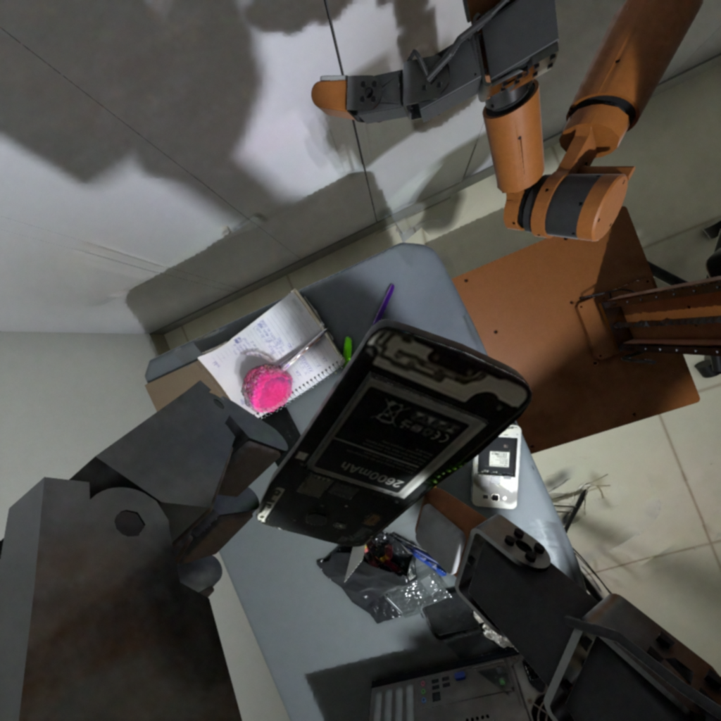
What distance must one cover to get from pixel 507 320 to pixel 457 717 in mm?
833

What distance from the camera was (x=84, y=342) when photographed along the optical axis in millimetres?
1031

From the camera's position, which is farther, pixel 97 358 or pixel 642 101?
pixel 97 358

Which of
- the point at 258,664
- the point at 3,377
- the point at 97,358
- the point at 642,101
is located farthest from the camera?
the point at 258,664

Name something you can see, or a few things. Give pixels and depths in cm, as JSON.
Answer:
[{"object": "pink round-headed stick", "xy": [270, 383], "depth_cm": 46.1}, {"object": "black open phone", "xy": [412, 348], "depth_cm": 10.1}, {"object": "black plastic bag", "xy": [361, 586], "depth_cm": 51.6}]

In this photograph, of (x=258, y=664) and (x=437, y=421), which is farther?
(x=258, y=664)

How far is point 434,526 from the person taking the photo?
14.2 cm

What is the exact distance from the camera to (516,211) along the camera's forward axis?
365 millimetres

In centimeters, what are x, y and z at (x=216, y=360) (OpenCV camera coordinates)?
(-25.9, -0.1, 52.2)

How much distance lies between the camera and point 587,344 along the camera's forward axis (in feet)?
2.723

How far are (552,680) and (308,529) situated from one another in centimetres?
12.1

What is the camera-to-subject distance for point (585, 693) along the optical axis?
0.094 m

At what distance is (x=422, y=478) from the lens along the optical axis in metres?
0.141

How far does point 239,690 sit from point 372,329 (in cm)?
162.8

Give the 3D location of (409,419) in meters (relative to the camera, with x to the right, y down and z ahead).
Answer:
(0.020, 0.024, 0.119)

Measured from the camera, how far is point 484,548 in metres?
0.125

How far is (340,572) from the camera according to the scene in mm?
529

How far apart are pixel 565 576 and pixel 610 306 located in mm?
875
